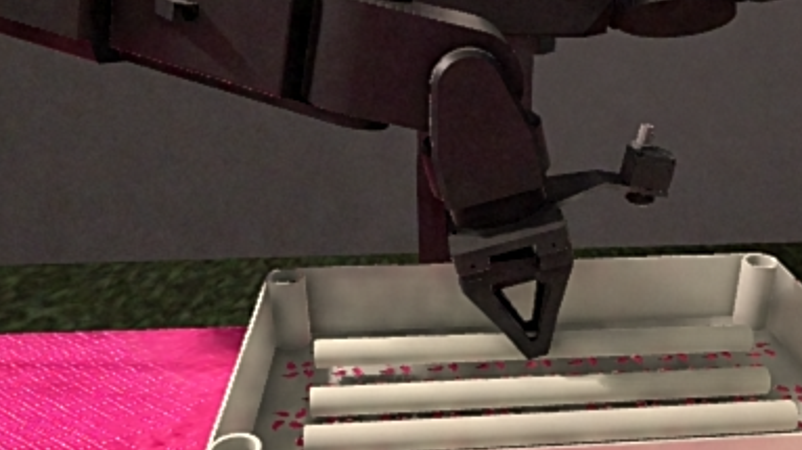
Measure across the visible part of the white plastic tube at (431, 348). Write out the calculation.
Real size ≈ 12.5 cm
Opposite edges: (314, 353), (514, 346)
Apparent size = √((514 − 314)² + (353 − 346)²) = 200 px
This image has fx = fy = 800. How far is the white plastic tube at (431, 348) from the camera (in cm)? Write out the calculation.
Distance = focal length × real size ÷ apparent size = 800 × 12.5 ÷ 200 = 50.0 cm
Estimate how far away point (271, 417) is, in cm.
48.1
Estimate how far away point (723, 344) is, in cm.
52.4
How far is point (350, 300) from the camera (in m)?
0.57
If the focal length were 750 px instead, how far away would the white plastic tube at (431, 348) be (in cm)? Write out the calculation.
Distance = focal length × real size ÷ apparent size = 750 × 12.5 ÷ 200 = 46.9 cm
